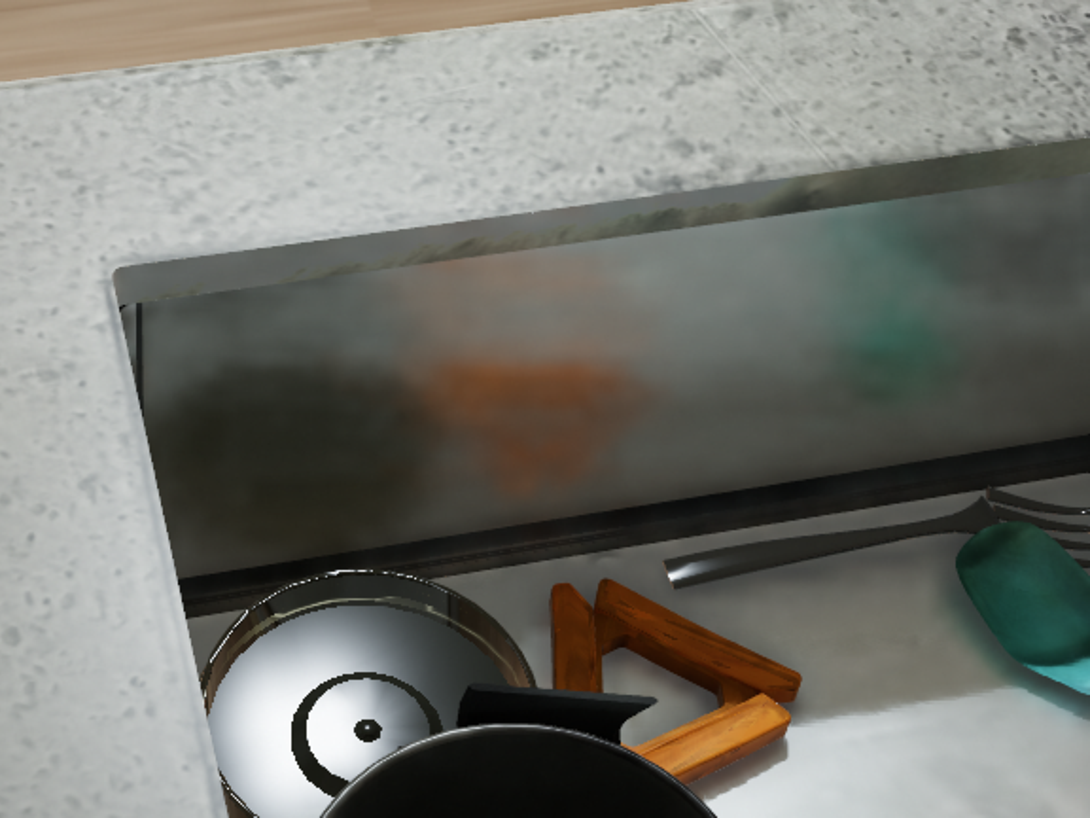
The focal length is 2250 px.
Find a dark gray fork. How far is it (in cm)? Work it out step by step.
Position in the image: (731, 563)
Opposite edges: (662, 561), (1068, 506)
Apparent size = √((1068 − 662)² + (561 − 506)²) = 410 px
Real size ≈ 14.7 cm
Depth = focal length × real size / apparent size = 2250 × 14.7 / 410 = 80.7 cm
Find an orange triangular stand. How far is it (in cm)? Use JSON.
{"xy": [752, 684], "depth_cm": 72.3}
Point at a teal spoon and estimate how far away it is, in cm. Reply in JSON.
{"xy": [1054, 627], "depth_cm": 75.2}
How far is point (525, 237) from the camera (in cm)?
66.1
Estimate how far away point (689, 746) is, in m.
0.706
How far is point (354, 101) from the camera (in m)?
0.681
